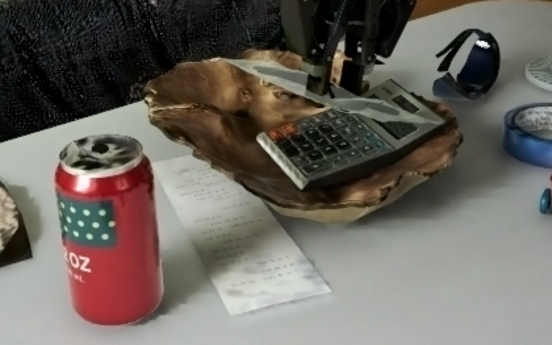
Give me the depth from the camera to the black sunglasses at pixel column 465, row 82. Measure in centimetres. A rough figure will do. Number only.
101
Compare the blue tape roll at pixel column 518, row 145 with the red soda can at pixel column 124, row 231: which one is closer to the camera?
red soda can
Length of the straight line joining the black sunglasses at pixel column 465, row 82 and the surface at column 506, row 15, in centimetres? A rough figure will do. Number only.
27
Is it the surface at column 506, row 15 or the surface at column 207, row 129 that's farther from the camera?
surface at column 506, row 15
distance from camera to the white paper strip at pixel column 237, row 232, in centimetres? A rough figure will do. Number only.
77
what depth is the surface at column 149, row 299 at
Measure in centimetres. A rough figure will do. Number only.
66
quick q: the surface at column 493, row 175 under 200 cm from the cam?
yes
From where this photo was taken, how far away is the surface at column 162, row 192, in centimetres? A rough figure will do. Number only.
83
